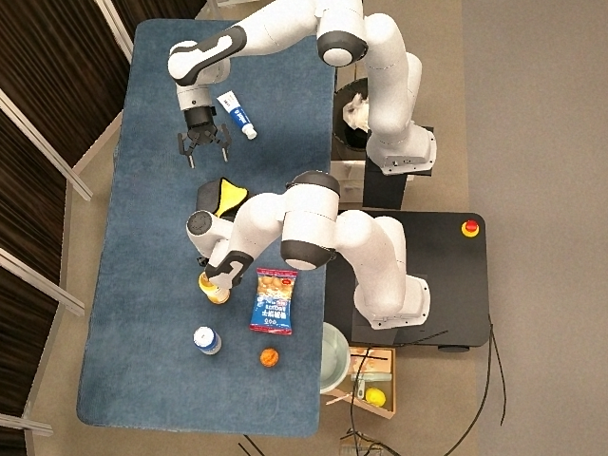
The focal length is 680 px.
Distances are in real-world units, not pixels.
How far from point <36, 318> is point <6, 233>? 0.38 metres.
At what distance from the camera does point <115, 112> appear? 2.81 metres.
i need the depth for point <473, 272> 2.62 metres.
Camera-wise, point <6, 233> or point <486, 335>, which is closer? Point <6, 233>.
Estimate the real-world distance between point <486, 335> and point <343, 182>. 0.80 metres.
depth of point <343, 182> 2.70 metres.
